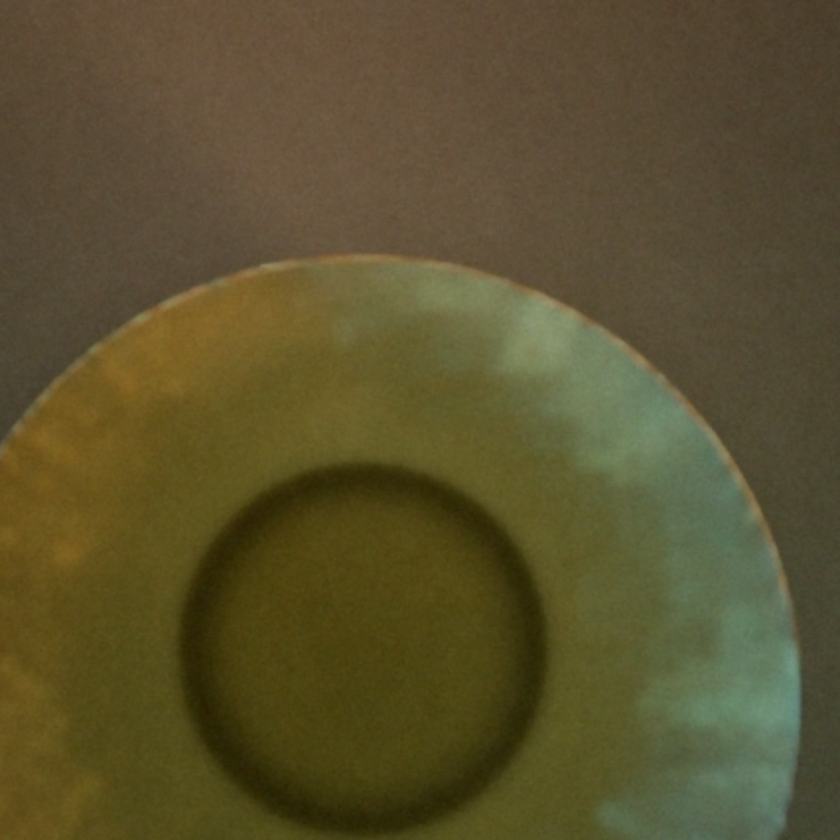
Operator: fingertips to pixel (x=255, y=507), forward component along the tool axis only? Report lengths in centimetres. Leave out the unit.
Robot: 7.4
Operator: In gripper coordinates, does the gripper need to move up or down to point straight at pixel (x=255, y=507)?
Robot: down
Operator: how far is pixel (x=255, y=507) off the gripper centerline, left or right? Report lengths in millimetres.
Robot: left: 13
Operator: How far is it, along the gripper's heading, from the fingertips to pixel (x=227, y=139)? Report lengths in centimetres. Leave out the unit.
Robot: 11.2
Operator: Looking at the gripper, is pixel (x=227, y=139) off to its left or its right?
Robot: left
